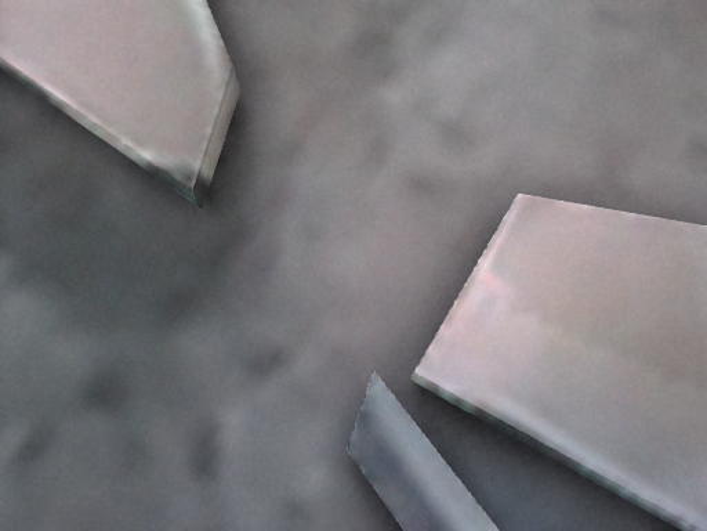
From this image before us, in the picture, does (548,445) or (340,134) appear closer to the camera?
(548,445)

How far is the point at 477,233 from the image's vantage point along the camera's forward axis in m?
0.129

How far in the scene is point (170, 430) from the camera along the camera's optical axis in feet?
0.394

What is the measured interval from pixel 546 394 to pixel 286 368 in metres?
0.040

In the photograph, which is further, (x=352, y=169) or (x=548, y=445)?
(x=352, y=169)

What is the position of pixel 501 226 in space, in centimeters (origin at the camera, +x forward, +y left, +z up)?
(12.0, -2.3, 0.6)

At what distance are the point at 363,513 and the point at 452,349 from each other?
29mm

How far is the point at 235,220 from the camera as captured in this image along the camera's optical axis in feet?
0.425

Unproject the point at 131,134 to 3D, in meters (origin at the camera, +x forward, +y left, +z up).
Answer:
(0.123, 0.036, 0.021)

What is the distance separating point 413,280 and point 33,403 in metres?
0.063

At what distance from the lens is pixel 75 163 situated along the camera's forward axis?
5.20 inches

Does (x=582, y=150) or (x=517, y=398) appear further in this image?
(x=582, y=150)

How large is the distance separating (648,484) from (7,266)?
10.5cm

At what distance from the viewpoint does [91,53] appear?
127 mm

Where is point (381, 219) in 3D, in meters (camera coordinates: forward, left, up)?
(0.130, -0.005, 0.008)

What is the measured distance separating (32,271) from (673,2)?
0.123 metres

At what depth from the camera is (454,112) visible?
13.5 cm

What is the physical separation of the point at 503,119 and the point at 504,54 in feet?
0.042

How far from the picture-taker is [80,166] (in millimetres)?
132

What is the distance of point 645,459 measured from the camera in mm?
110

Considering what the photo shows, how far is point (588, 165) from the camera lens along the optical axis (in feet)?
0.435
